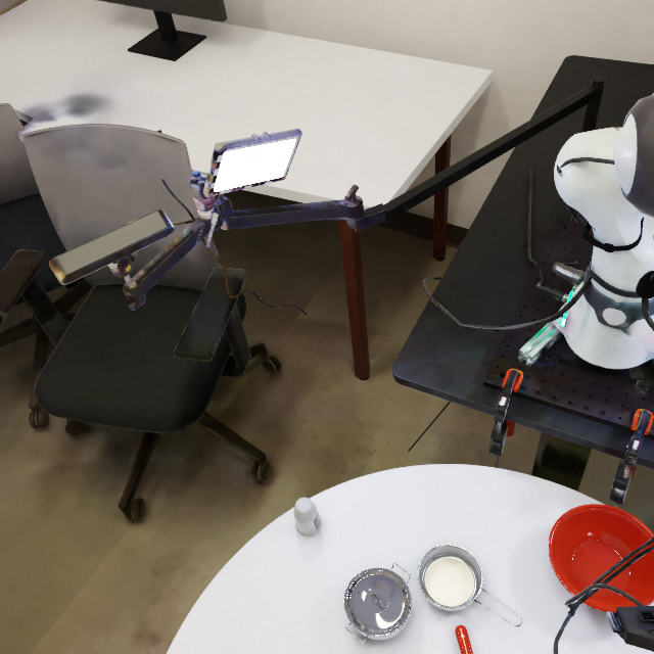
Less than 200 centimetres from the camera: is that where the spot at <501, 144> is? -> yes
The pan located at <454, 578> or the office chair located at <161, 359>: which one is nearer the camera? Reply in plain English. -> That's the pan.
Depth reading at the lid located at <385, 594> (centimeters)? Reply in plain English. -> I'd say 100 centimetres.
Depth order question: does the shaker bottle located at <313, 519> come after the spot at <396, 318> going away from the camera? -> no
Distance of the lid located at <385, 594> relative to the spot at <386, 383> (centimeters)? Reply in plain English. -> Somewhere around 123 centimetres.
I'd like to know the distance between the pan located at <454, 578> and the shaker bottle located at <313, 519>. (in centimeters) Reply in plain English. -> About 24 centimetres, straight-line.
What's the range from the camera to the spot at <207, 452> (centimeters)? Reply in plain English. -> Roughly 211 centimetres.
